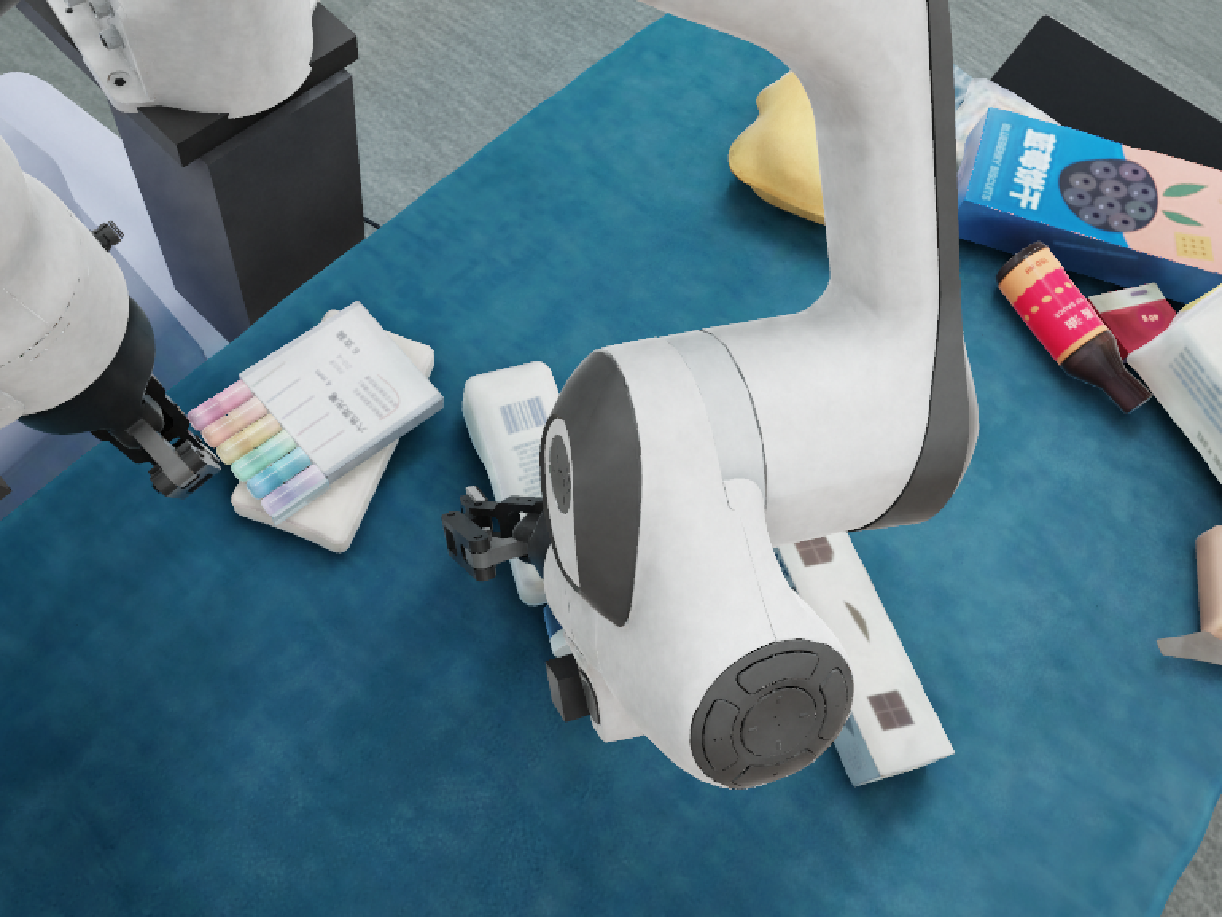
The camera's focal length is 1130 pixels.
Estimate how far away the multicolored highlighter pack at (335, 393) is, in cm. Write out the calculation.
True size ~ 13.5 cm
Edges: (231, 469), (400, 348)
Apparent size = sqrt((400 - 231)**2 + (469 - 348)**2) = 208 px
Depth = focal length * true size / apparent size = 1130 * 13.5 / 208 = 73.3 cm
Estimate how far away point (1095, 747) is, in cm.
75.6
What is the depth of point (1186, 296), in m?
0.913
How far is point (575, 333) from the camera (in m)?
0.832
